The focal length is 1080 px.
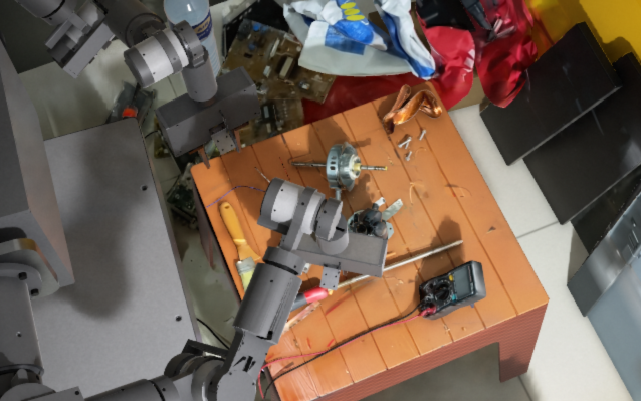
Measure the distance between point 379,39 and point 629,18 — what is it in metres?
0.562

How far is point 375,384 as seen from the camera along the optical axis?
1760mm

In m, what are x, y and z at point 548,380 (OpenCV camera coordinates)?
(0.436, 0.344, 2.074)

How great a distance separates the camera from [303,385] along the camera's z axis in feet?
5.623

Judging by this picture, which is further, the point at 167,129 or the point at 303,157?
the point at 303,157

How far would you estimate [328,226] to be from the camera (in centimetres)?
146.2

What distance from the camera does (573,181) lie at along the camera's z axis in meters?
2.082

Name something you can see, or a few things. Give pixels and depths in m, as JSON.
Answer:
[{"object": "black screen", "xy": [554, 82], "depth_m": 1.960}, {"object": "silver motor component", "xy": [343, 177], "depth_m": 1.823}, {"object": "black multimeter", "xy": [450, 294], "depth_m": 1.705}, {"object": "yellow bristle brush", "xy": [239, 241], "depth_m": 1.811}]

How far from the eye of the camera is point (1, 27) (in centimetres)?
268.3

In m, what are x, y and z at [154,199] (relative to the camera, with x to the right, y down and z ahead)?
(-0.289, -0.002, 1.881)

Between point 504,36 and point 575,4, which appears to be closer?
point 575,4

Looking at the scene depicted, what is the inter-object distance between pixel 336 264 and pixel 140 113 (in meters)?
0.829

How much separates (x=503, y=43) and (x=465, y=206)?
0.468m

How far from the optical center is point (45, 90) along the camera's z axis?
2363 millimetres

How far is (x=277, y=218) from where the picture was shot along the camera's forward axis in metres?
1.480

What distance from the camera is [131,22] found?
1611 millimetres

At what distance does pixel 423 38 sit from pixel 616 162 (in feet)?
1.809

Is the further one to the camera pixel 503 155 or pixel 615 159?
pixel 503 155
